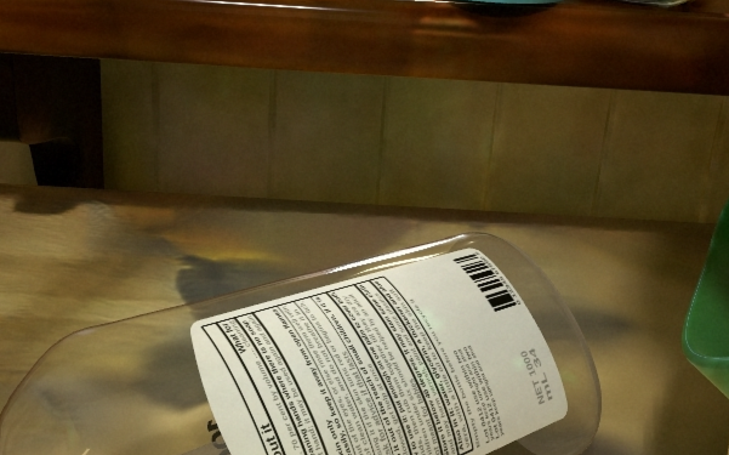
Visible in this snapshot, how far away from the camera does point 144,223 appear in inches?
21.82

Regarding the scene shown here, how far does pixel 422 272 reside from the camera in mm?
314

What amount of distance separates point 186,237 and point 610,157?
32.1 centimetres

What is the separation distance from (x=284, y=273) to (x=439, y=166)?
205 millimetres

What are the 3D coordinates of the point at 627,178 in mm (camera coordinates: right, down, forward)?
(197, -36, 668)

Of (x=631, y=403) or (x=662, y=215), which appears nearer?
(x=631, y=403)

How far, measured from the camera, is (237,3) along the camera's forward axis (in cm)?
44.5

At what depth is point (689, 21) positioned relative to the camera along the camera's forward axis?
45.3cm

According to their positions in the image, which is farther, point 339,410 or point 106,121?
point 106,121

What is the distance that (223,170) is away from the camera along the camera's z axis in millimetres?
663

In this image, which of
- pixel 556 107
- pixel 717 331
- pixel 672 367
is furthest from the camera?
pixel 556 107

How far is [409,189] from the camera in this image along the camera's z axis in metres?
0.67

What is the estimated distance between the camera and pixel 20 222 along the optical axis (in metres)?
0.54

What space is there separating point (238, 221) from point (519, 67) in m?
0.21

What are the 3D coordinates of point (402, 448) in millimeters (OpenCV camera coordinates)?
(11, 67, 270)

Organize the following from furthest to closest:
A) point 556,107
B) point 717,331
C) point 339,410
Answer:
1. point 556,107
2. point 717,331
3. point 339,410

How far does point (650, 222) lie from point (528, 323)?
1.075 ft

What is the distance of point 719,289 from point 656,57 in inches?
6.37

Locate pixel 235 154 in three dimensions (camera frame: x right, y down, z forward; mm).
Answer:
(-95, -54, 658)

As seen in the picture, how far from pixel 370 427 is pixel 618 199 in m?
0.46

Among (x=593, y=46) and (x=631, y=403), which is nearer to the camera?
(x=631, y=403)

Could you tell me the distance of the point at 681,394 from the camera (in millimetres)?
405

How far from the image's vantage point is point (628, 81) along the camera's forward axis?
0.46 meters
